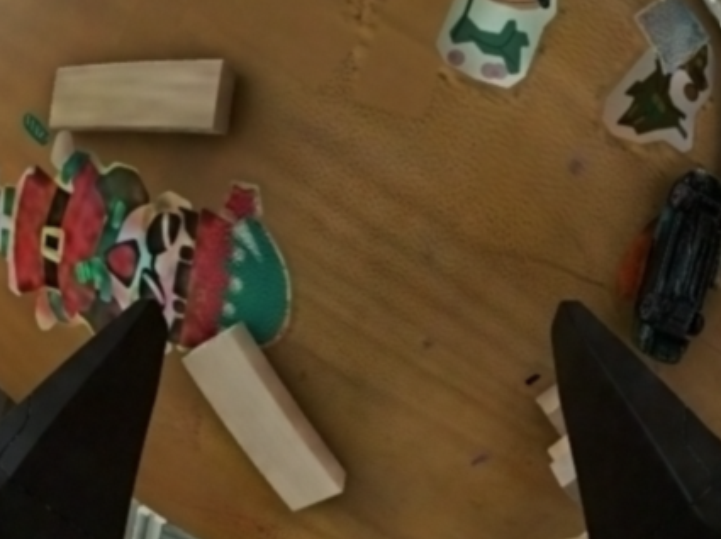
Query: Depth to the black toy car at (667, 317), please.
Result: 14.3 centimeters
Query: Depth to the wooden block at (82, 88), please.
Result: 13.5 centimeters
Query: Depth to point (187, 451), please.
Result: 17.5 centimeters
Query: Depth to point (475, 141), please.
Result: 15.4 centimeters
Query: For the next grasp on the black toy car at (667, 317), shift left or shift right?
Result: right
Query: By how much, and which way, is the wooden block at (82, 88) off to the side of the gripper?
Result: 10.8 centimeters left
Query: Give the lateral move that would center the gripper on point (475, 141).
Result: 3.7 centimeters right
Query: You're trying to reach point (187, 451). Move left or right?
Result: left
